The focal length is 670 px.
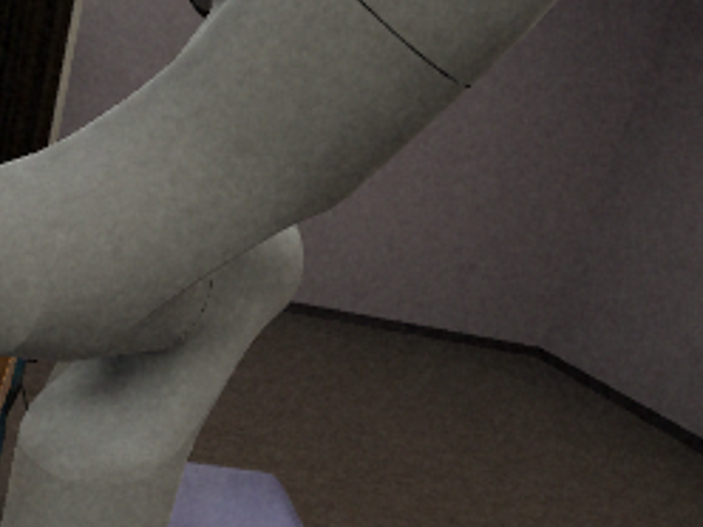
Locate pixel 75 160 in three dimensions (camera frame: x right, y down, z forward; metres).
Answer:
(-0.131, -0.049, 0.297)

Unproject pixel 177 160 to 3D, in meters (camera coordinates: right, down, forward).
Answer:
(-0.080, -0.047, 0.296)

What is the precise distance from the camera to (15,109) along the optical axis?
1.827 m

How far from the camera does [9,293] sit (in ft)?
0.895

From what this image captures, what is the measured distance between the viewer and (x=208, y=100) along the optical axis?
294 millimetres

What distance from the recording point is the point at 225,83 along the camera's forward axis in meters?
0.291

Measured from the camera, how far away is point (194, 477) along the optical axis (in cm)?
76.7

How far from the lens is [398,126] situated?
1.009 feet

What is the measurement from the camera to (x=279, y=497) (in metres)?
0.795

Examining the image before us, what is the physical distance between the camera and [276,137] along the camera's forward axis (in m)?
0.294

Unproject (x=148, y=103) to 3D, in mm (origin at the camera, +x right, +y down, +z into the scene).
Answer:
(-97, -77, 308)

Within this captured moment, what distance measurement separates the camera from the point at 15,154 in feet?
6.122
